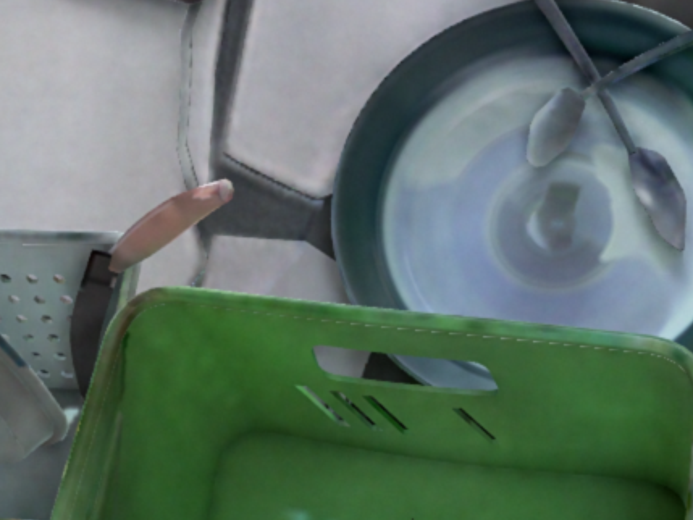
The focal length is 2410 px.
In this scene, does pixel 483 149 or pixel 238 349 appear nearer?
pixel 238 349

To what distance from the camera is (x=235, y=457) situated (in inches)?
52.36

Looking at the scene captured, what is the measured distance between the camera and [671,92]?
1347 mm

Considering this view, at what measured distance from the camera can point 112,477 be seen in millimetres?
1218

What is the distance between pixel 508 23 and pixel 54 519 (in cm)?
40.4

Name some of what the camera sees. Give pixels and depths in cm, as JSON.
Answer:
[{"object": "spoon", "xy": [546, 133], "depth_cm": 135.4}]

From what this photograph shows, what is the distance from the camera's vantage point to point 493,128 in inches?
54.02

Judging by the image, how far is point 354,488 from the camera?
4.285ft

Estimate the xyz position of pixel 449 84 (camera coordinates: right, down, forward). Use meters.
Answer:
(0.059, -0.100, 1.374)

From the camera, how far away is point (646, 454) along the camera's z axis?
1240mm

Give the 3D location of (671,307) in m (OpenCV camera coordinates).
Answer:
(0.176, 0.026, 1.304)

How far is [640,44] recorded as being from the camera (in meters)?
1.356

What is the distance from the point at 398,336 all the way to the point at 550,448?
0.403 ft

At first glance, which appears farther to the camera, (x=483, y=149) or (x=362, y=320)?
(x=483, y=149)

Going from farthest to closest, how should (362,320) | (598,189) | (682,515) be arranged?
(598,189) → (682,515) → (362,320)

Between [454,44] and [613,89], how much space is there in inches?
3.70

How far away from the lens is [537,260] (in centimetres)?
133.4

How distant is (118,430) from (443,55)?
30.7 cm
